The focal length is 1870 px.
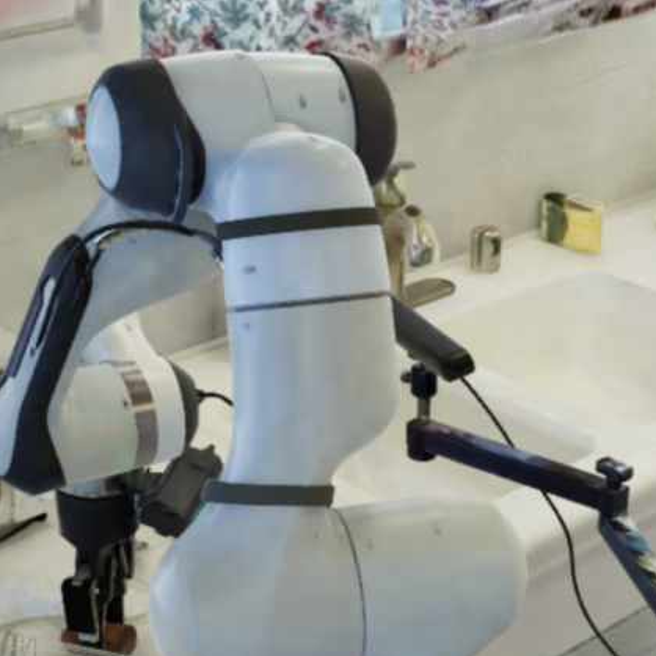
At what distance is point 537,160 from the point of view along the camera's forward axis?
9.330 feet

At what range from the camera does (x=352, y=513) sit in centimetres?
123.5

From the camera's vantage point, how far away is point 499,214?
9.251ft

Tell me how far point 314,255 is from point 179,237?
250mm

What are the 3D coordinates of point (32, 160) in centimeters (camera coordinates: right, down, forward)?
(-34.1, -19.2, 219.9)

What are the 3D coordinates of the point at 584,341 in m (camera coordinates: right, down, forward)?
(0.386, 0.020, 2.798)

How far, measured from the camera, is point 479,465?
5.949ft

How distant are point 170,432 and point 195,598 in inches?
16.97

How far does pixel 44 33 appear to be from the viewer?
178.4 cm

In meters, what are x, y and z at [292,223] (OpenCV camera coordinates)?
(-0.022, -0.066, 1.194)

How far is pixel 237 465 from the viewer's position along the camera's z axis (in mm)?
1217

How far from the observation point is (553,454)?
7.621ft

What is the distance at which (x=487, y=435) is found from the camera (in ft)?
7.881

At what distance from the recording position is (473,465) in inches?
71.59
